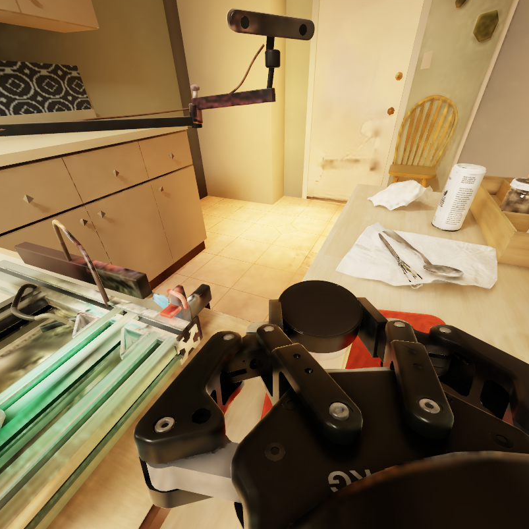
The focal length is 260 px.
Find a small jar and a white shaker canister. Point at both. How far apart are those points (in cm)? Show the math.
Small jar: at (522, 197), depth ≈ 43.9 cm
White shaker canister: at (470, 180), depth ≈ 44.6 cm
Gap in the image plane ≈ 9.0 cm
Depth gap = 44.6 - 43.9 = 0.7 cm
Straight-line distance = √(gap in the image plane² + depth gap²) = √(9.0² + 0.7²) = 9.0 cm
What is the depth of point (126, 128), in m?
0.605
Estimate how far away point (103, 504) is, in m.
0.213
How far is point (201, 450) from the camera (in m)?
0.072
